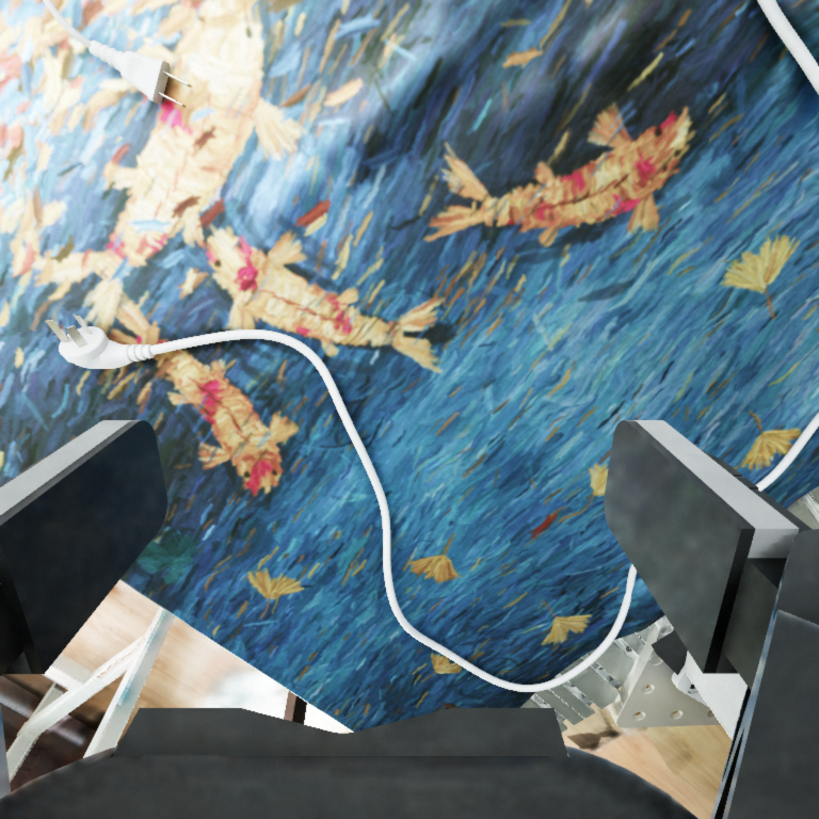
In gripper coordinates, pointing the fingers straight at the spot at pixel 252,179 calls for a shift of 10.6 cm left and 6.9 cm up.
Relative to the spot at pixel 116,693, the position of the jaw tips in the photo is higher.
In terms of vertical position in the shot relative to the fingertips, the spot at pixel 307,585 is further down.
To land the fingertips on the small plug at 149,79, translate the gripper 15.9 cm left, 12.6 cm up and 28.1 cm forward.
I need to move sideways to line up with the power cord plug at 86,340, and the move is 23.4 cm left.
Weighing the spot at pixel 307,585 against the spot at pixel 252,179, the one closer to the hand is the spot at pixel 252,179.
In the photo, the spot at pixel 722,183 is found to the right of the gripper.
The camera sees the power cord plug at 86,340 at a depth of 37.8 cm.
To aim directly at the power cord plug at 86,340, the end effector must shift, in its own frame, down.
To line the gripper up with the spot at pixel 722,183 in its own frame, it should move 23.6 cm right and 6.8 cm up.
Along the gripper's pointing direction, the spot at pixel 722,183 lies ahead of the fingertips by 31.9 cm.
